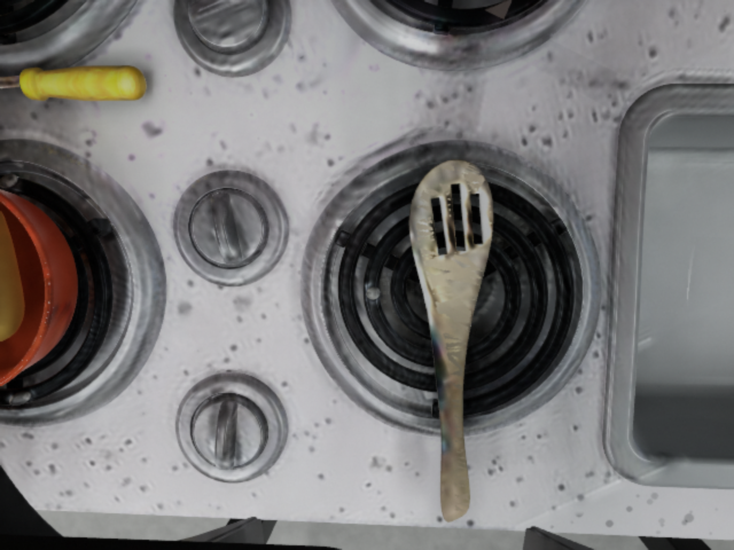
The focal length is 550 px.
Q1. Report the depth value at the wooden slotted spoon at x=449, y=307.
1: 23.3 cm
2: 33.4 cm
A1. 1

Q2. Estimate the distance between the camera and the surface at x=445, y=350.
1: 23.3 cm
2: 15.9 cm
3: 10.9 cm
A2. 1

Q3. Need depth of the yellow handled utensil at x=51, y=83 from the camera.
1: 24.2 cm
2: 97.5 cm
3: 48.6 cm
4: 195.8 cm
A3. 1

Q4. Need depth of the stove knob at x=219, y=224 from the camera.
1: 23.6 cm
2: 44.0 cm
A4. 1

Q5. Less than 11 cm from the camera: is that where the surface at x=104, y=117 is?
1: Yes
2: No
A5. 2

